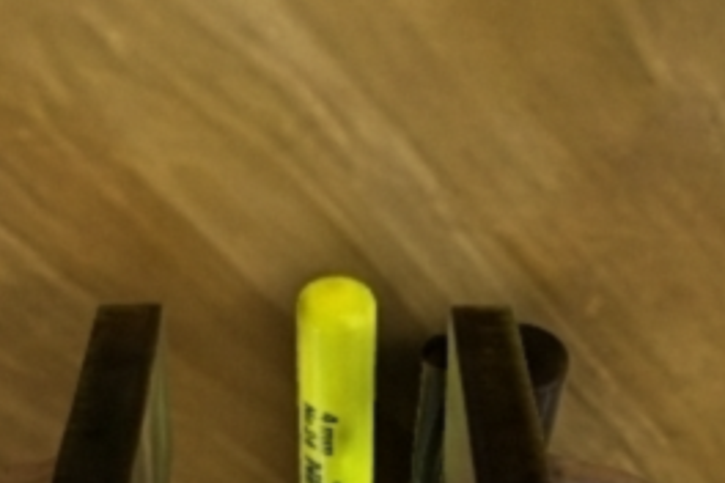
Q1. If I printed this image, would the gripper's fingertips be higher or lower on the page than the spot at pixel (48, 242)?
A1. lower

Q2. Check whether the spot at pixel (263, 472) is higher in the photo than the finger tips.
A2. no

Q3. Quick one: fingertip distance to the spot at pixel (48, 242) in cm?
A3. 3.4

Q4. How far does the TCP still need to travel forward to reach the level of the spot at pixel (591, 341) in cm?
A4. 1.4

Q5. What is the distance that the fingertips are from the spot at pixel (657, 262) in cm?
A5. 4.3

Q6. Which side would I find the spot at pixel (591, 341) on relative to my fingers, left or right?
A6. right

